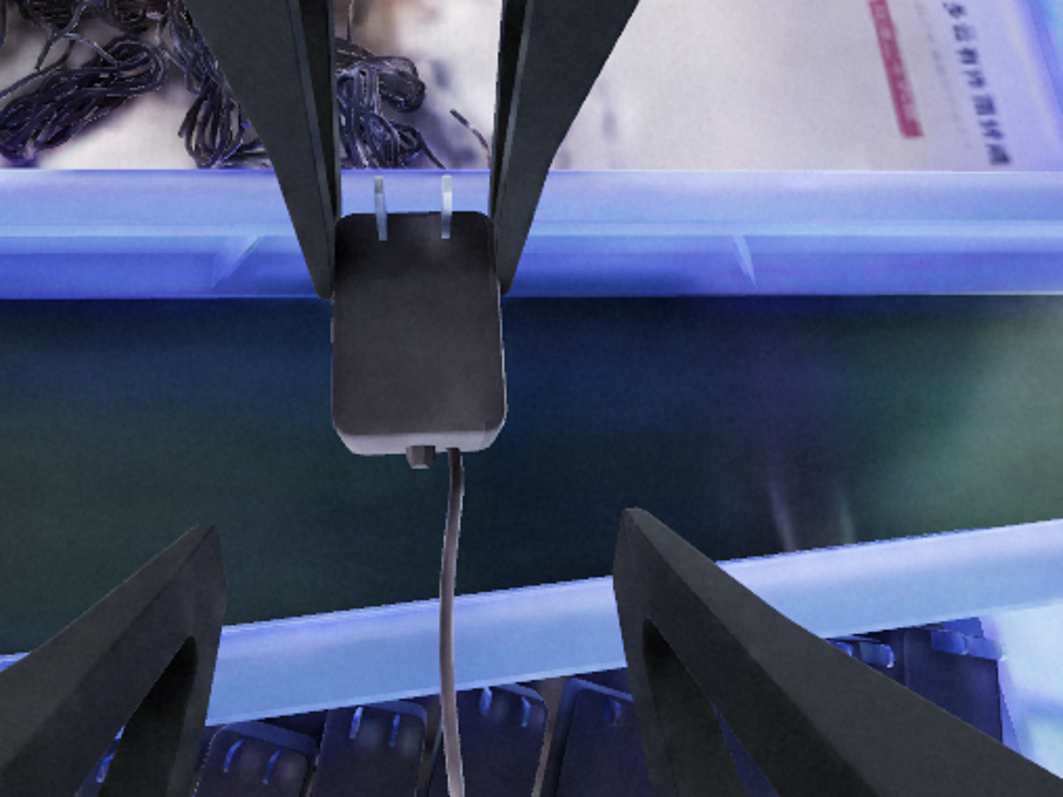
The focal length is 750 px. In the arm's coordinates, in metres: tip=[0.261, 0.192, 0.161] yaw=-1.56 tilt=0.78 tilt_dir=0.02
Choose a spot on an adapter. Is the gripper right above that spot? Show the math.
Adapter: pixel (394, 289)
Where the gripper would land: (424, 560)
Gap right in the image ≈ -0.005 m
Gap up in the image ≈ 0.050 m
Image right, in the arm's axes = (cos(yaw), sin(yaw)) = (cos(-1.56), sin(-1.56)) = (0.011, -1.000)
Image up, in the arm's axes = (-sin(yaw), cos(yaw)) = (1.000, 0.011)
Move = gap right * image right + gap up * image up = -0.005 * (0.011, -1.000) + 0.050 * (1.000, 0.011) = (0.050, 0.006) m
Target = tip + move = (0.261, 0.192) + (0.050, 0.006) = (0.311, 0.198) m
Length of the move = sqrt(0.050^2 + 0.006^2) = 0.050 m
Lined up (within 0.02 m)? 0.050 >= 0.02, so no
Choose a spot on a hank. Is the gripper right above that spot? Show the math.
Hank: pixel (88, 84)
Where the gripper would land: (424, 560)
Gap right in the image ≈ -0.154 m
Gap up in the image ≈ 0.210 m
Image right, in the arm's axes = (cos(yaw), sin(yaw)) = (cos(-1.56), sin(-1.56)) = (0.011, -1.000)
Image up, in the arm's axes = (-sin(yaw), cos(yaw)) = (1.000, 0.011)
Move = gap right * image right + gap up * image up = -0.154 * (0.011, -1.000) + 0.210 * (1.000, 0.011) = (0.208, 0.156) m
Target = tip + move = (0.261, 0.192) + (0.208, 0.156) = (0.469, 0.348) m
Length of the move = sqrt(0.208^2 + 0.156^2) = 0.260 m
Lined up (within 0.02 m)? 0.260 >= 0.02, so no
